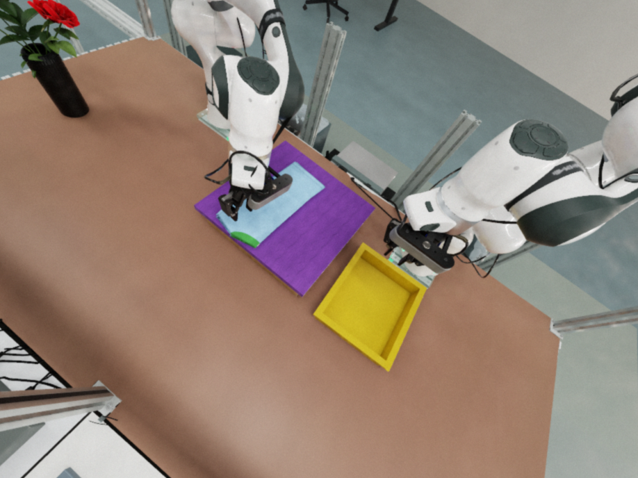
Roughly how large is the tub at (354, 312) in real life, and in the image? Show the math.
Real size ≈ 29.0 cm
Opposite edges: (336, 280), (407, 329)
Size in the image = √((407 − 336)² + (329 − 280)²) = 86 px
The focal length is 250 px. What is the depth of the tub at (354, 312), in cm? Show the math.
Depth = focal length × real size / size in the image = 250 × 29.0 / 86 = 84.3 cm
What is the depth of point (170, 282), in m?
0.795
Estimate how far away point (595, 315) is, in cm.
94.1
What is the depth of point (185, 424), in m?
0.655
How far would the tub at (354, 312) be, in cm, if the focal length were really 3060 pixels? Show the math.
Depth = focal length × real size / size in the image = 3060 × 29.0 / 86 = 1031.9 cm
